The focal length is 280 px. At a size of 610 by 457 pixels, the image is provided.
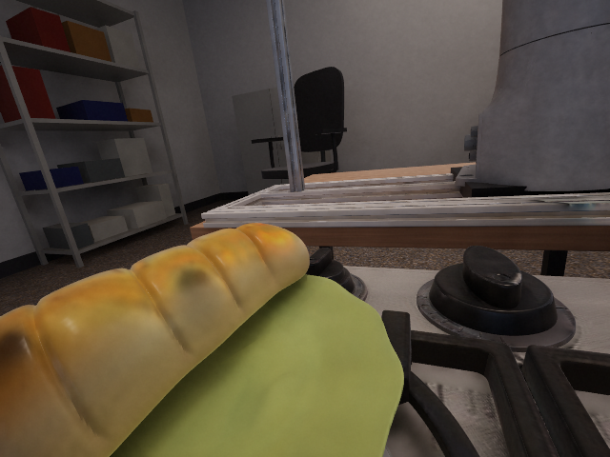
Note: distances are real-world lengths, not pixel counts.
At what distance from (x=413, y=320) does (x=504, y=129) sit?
0.931 feet

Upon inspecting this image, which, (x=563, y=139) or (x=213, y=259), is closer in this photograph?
(x=213, y=259)

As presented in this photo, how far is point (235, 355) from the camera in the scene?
0.083 m

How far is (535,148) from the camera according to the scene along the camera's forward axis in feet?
0.927

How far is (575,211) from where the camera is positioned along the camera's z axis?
24.6 cm

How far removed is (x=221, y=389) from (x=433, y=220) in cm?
26.1

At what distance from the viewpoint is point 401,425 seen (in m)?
0.081

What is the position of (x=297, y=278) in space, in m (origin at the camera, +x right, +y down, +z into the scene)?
(-0.003, 0.019, 0.106)

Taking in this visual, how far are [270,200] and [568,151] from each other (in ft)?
1.252

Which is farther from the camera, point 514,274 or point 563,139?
point 563,139

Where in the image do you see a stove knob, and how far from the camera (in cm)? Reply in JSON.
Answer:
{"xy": [470, 298], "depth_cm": 11.7}

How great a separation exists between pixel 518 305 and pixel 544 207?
0.635ft

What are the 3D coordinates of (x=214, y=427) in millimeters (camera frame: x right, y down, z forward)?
(-20, 44, 62)

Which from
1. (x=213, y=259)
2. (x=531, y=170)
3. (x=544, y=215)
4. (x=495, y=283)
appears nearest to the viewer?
(x=213, y=259)

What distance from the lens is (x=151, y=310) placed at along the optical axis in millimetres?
58

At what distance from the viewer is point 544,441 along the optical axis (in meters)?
0.064

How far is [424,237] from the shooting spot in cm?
29.4

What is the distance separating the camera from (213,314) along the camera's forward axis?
0.223ft
